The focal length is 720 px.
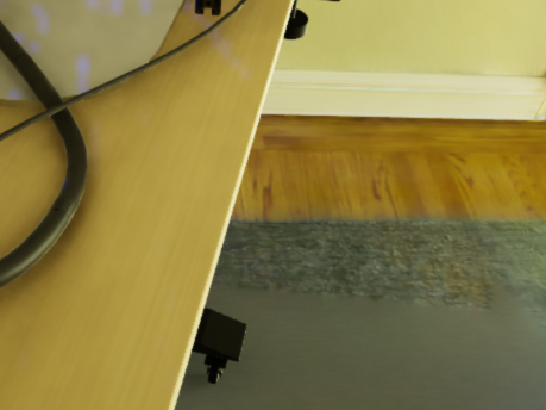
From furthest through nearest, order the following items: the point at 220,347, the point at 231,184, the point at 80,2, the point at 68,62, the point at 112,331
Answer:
the point at 220,347, the point at 80,2, the point at 68,62, the point at 231,184, the point at 112,331

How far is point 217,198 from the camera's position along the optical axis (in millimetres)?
433

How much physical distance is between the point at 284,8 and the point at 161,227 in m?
0.26

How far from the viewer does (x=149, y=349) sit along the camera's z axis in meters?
0.36

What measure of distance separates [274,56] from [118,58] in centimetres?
11.7

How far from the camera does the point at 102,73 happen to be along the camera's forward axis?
49.2cm

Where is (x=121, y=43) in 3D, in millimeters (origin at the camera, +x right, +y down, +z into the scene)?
(-110, -117, 518)

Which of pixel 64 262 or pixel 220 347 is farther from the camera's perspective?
pixel 220 347

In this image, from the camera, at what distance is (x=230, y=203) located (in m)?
0.43

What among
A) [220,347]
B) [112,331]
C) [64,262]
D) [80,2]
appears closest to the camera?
[112,331]

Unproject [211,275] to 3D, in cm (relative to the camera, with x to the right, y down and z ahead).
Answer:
(-3.5, 4.0, 40.1)

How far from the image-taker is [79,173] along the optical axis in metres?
0.41

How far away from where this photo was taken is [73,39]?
1.687 ft

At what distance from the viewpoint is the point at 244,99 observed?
19.76 inches

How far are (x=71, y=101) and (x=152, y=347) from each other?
16.6cm

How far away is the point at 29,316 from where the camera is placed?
360mm

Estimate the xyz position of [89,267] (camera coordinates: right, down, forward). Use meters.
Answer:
(-0.099, 0.034, 0.386)

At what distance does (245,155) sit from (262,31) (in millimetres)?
143

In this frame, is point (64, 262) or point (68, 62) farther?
point (68, 62)

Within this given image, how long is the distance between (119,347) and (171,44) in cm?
26.3

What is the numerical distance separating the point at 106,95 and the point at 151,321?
0.610 ft

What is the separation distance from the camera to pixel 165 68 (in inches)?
20.27

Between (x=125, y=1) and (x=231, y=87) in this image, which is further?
(x=125, y=1)
